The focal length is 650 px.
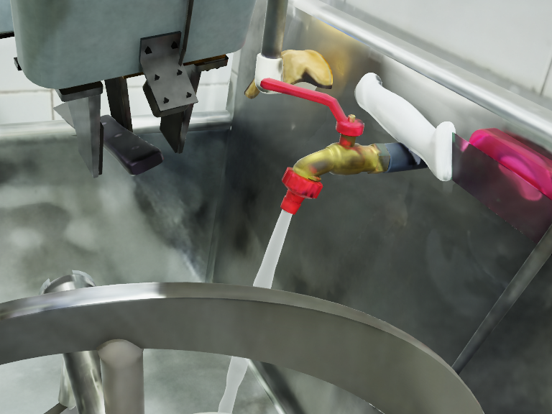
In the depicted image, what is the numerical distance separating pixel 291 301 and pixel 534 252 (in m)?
0.231

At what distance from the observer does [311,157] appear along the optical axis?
52.5 centimetres

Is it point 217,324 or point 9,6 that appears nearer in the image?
point 217,324

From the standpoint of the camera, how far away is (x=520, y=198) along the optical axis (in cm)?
46.8

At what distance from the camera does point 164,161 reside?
37.72 inches

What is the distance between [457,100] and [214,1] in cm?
23.8

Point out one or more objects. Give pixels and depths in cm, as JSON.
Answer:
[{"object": "brass tap", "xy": [358, 161], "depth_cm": 53.5}, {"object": "black handled knife", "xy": [133, 159], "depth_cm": 49.7}, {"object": "tan sponge cloth", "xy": [303, 65], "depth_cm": 68.7}, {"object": "white handled knife", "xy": [513, 204], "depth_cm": 47.4}]

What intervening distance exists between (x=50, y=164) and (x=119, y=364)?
0.636 meters

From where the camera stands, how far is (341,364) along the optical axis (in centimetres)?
31.7

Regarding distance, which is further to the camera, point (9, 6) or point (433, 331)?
point (433, 331)

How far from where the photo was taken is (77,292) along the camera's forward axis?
0.907 ft

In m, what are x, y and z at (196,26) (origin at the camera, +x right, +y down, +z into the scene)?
(-0.051, -0.116, 0.421)

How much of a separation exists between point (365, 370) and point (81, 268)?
2.435 ft

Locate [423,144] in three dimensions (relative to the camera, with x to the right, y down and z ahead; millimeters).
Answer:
(123, -52, 539)

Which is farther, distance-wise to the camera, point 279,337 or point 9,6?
point 9,6

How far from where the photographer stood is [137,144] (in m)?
0.517

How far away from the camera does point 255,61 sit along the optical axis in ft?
2.902

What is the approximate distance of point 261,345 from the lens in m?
0.305
